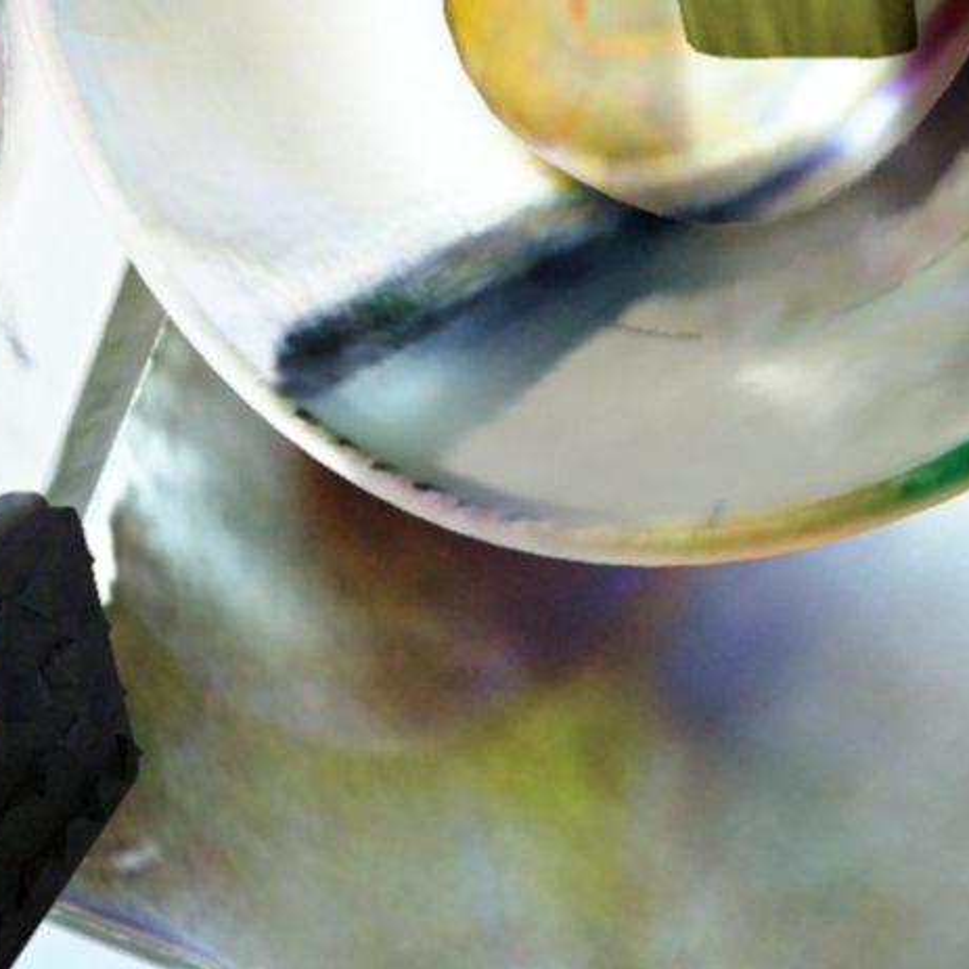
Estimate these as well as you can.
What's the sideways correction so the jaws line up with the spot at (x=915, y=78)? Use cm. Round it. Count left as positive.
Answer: -4
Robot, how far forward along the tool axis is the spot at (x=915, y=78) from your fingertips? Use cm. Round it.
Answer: 9
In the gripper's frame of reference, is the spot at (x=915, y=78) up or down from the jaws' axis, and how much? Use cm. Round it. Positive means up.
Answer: +4
